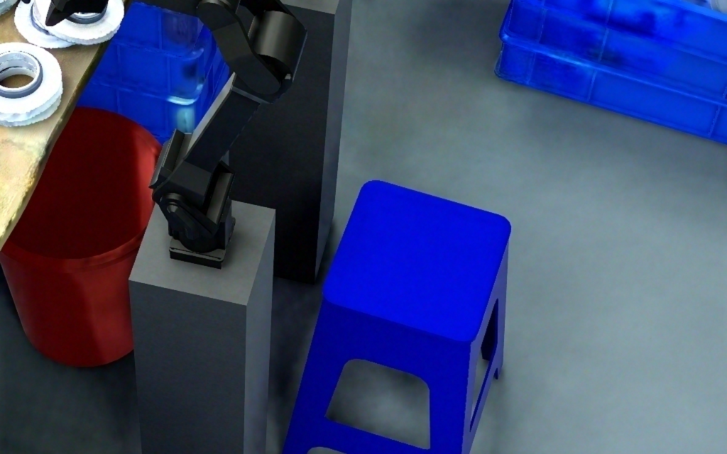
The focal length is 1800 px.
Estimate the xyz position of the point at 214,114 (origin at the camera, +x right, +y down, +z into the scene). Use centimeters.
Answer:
(-15.5, -11.7, 187.0)

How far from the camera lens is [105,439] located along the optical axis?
2667 millimetres

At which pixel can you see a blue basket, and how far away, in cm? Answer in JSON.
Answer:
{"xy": [519, 59], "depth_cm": 307.0}

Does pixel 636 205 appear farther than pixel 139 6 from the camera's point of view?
Yes

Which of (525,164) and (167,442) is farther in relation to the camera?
(525,164)

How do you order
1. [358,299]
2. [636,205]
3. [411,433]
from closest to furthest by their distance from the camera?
[358,299], [411,433], [636,205]

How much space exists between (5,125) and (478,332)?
0.655 metres

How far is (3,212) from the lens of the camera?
2.108m

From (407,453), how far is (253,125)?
514mm

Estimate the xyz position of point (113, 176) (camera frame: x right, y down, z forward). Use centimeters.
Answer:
(-37.4, -7.6, 268.6)

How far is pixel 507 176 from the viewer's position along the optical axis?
2.996 metres

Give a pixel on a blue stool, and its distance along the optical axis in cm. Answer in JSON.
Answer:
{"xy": [445, 262], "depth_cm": 238.4}

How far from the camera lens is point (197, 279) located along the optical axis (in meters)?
2.075

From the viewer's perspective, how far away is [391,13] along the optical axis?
318.6 cm

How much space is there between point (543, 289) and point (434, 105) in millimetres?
404

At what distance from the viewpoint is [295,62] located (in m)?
1.781

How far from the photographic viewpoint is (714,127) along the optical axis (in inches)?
120.00

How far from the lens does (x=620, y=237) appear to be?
2938 millimetres

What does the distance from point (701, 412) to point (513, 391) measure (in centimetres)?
29.0
